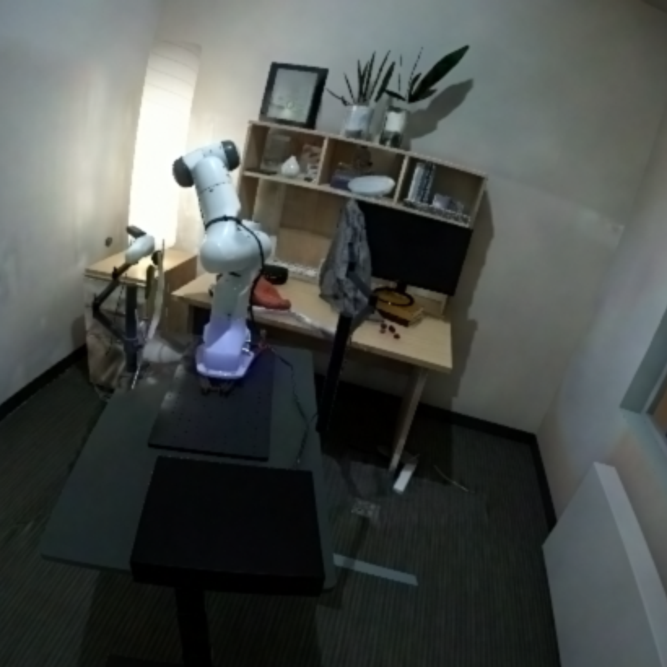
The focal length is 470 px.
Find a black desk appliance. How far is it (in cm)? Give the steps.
Location: (402, 252)
Edge pixels: (392, 305), (415, 213)
Size in the image = √((415 − 392)² + (305 − 213)²) = 95 px
Real size ≈ 43.0 cm
Depth = focal length × real size ÷ size in the image = 470 × 43.0 ÷ 95 = 212.7 cm
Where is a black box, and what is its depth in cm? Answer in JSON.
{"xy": [210, 519], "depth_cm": 82.0}
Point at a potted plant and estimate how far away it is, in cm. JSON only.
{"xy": [363, 117], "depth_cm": 195.4}
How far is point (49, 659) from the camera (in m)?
1.055
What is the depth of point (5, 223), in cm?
152.0
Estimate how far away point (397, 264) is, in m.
2.093
